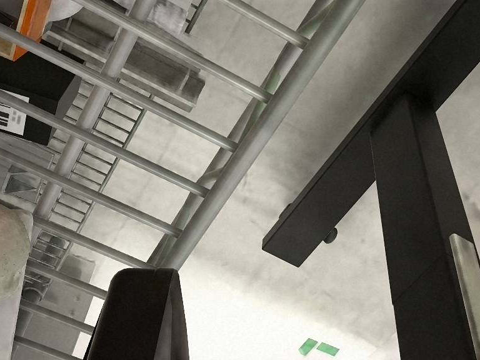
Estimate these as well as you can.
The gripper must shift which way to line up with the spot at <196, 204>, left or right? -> It's left for the spot at <196, 204>.
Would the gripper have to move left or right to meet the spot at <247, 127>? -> From what I can see, left.
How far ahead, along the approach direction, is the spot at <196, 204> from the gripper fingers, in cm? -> It's 13.5 cm.
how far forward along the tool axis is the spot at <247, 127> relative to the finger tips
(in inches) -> It's 4.7 in.
